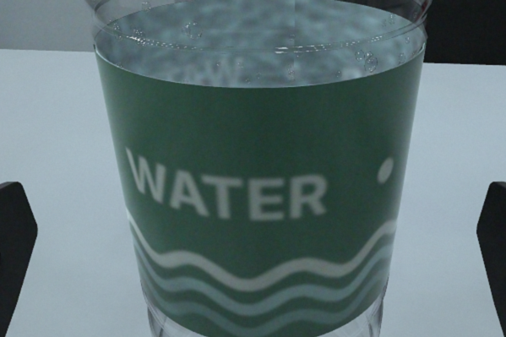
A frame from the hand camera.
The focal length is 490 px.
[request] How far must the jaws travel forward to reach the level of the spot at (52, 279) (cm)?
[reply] 6.0
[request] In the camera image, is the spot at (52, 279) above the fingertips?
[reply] no
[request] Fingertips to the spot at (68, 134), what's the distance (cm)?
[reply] 25.5
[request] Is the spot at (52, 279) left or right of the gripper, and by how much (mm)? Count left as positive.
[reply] 90
